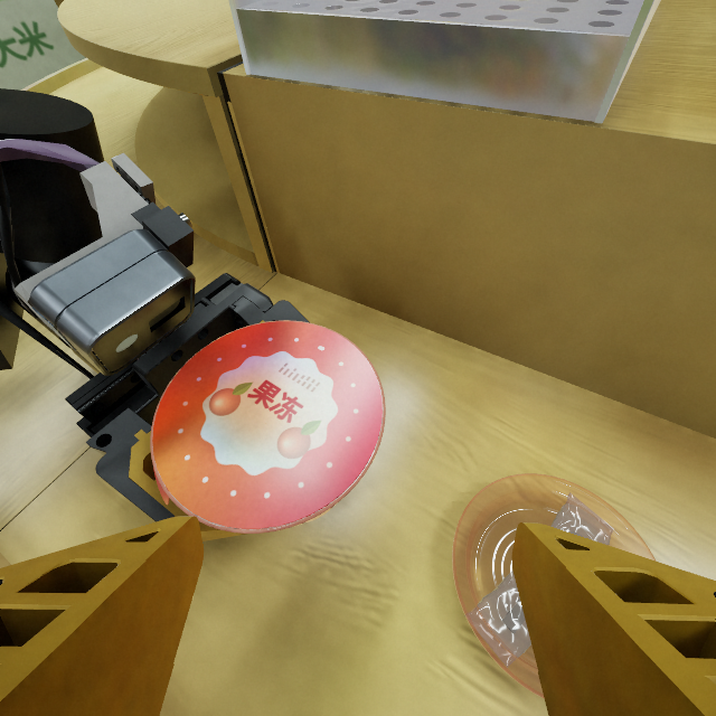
> the pink jelly cup @ [261, 402] further than 60 mm from cam
Reply YES or NO.
YES
> Camera-to-surface at [169, 358] range? Report lengths in millimetres.
approximately 172 mm
> Which lies at a shorter distance from the camera: the surface at [167, 178] or the surface at [179, 288]?
the surface at [179, 288]
> what is distance of the surface at [460, 357] to the camera
Report lengths in millimetres.
approximately 259 mm
> Depth of the surface at [225, 674] from the viewer? Report lengths in millimetres.
approximately 162 mm
> Depth to the surface at [678, 181], please. Report lengths in millimetres.
approximately 141 mm
> How much distance separates the camera from the surface at [87, 375]? Report lengths in millimetres.
approximately 209 mm
